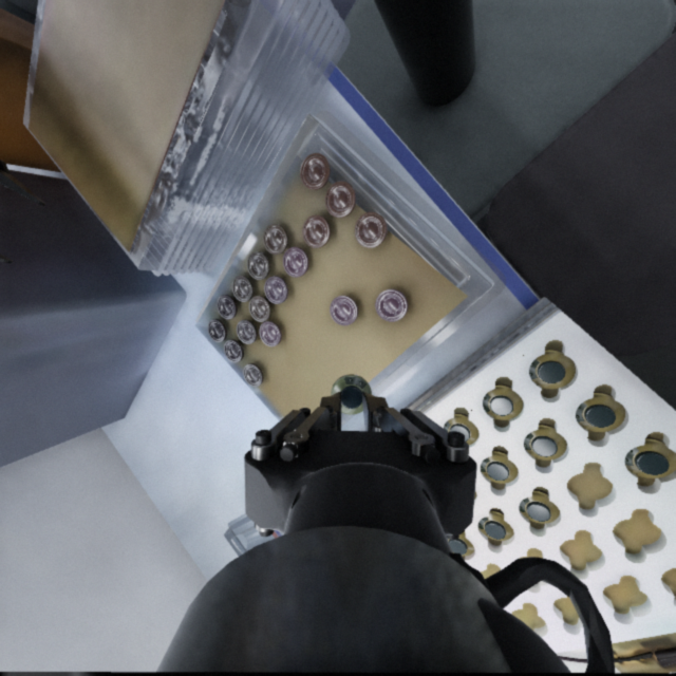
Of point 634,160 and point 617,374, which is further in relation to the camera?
point 634,160

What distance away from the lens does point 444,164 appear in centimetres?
70.8

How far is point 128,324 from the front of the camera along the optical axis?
45.3cm

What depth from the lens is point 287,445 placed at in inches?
4.64

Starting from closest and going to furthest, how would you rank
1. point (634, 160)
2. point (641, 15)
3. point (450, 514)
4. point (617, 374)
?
point (450, 514) < point (617, 374) < point (634, 160) < point (641, 15)

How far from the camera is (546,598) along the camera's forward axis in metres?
0.282

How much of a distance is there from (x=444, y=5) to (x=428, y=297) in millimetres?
444

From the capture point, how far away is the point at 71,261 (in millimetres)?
402

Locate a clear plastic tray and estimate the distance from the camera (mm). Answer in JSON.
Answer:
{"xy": [404, 216], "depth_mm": 286}

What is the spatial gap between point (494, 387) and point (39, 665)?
2.760 feet

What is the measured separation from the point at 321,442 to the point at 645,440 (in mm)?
255

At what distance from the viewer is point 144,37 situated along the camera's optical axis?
0.887ft

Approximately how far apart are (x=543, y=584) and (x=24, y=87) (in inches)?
33.36

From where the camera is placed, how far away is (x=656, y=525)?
9.06 inches

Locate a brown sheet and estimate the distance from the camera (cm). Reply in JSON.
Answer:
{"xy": [91, 126], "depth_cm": 32.9}

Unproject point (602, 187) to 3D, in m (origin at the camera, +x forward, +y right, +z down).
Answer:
(0.453, 0.399, -0.227)

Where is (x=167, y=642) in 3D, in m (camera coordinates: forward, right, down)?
(0.611, -0.346, 0.619)

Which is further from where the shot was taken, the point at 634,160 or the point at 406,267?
the point at 634,160

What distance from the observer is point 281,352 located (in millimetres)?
391
